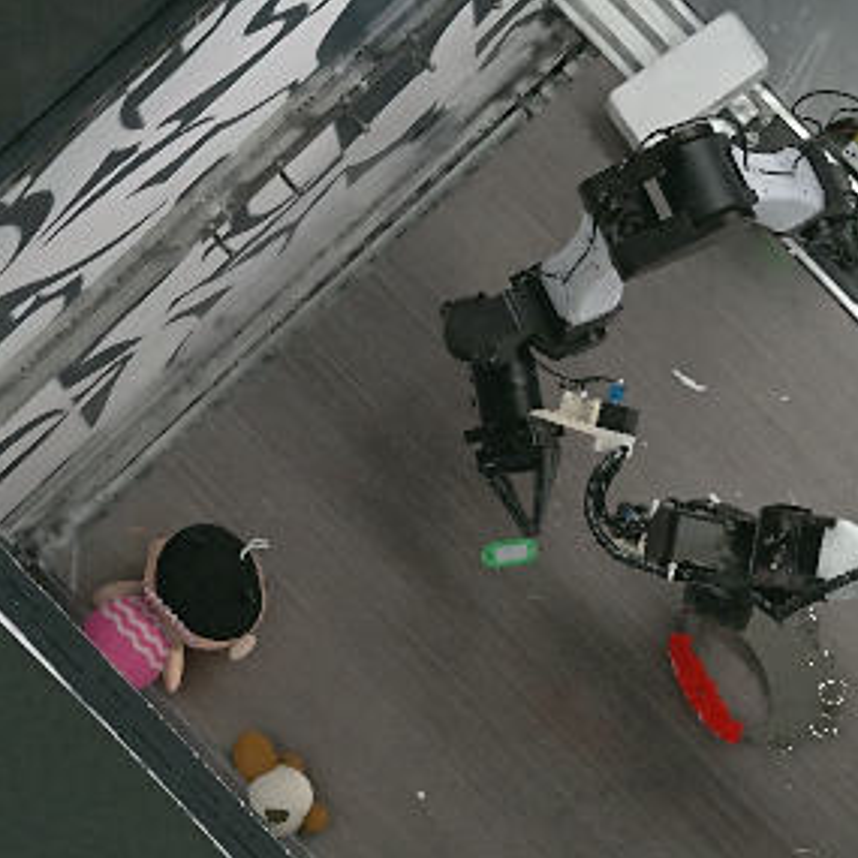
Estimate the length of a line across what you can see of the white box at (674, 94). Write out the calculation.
Actual size ≈ 14.9 cm
Edge pixels: (622, 132), (753, 39)
Size in the image = √((753 − 622)² + (132 − 39)²) = 161 px
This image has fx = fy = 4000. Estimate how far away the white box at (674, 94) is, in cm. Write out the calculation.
Distance from the camera = focal length × actual size / size in the image = 4000 × 14.9 / 161 = 370.2 cm
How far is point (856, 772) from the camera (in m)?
3.688
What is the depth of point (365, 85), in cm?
329.8
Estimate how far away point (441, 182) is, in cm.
375.3
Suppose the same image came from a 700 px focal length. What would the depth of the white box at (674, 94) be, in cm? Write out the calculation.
Distance from the camera = focal length × actual size / size in the image = 700 × 14.9 / 161 = 64.8 cm
